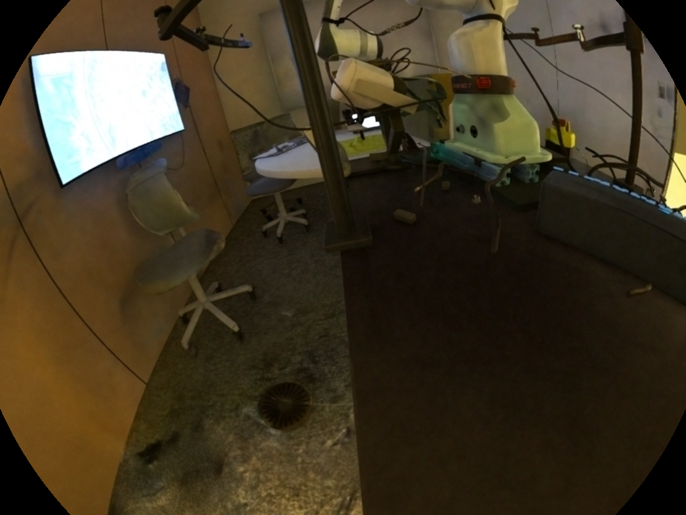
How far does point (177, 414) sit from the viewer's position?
86.6 cm

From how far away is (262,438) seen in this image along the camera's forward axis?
0.775 meters

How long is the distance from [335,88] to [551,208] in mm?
375

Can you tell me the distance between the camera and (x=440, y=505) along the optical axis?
0.081m

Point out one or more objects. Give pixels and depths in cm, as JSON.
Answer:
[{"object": "chair", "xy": [147, 204], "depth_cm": 110.5}, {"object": "long dark grey box", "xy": [609, 211], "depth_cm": 15.1}]

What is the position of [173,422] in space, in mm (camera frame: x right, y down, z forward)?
(-774, 752, 833)

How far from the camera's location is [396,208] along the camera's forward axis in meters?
0.356

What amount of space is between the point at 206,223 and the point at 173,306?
82.8 cm

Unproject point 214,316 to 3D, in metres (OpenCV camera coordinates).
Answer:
(-0.776, 0.357, 1.394)

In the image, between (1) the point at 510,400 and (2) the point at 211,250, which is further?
(2) the point at 211,250

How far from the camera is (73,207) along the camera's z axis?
2.360 feet

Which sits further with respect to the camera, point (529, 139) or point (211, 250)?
point (211, 250)

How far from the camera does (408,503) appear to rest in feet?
0.284

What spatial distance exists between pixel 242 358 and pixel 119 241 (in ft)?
3.052

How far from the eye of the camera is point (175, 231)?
154.7cm

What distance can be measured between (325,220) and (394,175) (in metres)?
1.668

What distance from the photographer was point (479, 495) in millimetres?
79

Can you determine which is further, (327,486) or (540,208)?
(327,486)
